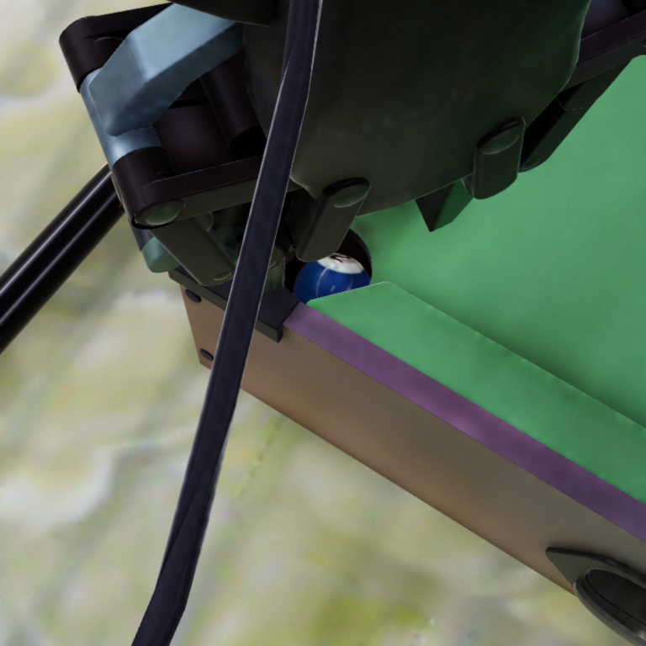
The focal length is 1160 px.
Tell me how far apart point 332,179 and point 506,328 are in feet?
0.442

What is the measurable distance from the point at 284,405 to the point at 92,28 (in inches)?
7.14

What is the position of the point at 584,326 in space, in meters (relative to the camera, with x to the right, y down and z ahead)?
(0.076, 0.001, 0.338)

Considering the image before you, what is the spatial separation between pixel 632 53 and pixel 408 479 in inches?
6.66

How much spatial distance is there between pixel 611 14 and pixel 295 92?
0.563 feet

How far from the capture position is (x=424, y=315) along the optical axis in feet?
1.052

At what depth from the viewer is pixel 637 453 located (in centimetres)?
30.2

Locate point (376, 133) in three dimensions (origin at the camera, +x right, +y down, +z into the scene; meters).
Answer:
(0.009, -0.032, 0.199)

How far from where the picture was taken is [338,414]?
351mm

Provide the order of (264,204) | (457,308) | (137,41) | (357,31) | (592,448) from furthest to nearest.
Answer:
1. (457,308)
2. (592,448)
3. (137,41)
4. (357,31)
5. (264,204)

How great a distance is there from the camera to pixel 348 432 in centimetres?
35.9

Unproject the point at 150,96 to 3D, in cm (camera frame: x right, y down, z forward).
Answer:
(-3.0, -3.9, 20.1)

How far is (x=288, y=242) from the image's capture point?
0.248 meters

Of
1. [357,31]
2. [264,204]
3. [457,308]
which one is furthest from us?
[457,308]

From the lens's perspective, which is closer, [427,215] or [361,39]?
[361,39]

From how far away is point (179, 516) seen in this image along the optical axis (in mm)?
67

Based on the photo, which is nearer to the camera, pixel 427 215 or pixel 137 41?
pixel 137 41

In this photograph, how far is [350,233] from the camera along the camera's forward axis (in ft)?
1.166

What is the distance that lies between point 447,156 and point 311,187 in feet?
0.096

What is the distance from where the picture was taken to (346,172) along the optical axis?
21.5cm

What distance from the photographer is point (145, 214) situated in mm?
207

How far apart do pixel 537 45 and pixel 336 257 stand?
6.73 inches

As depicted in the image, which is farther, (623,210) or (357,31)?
(623,210)
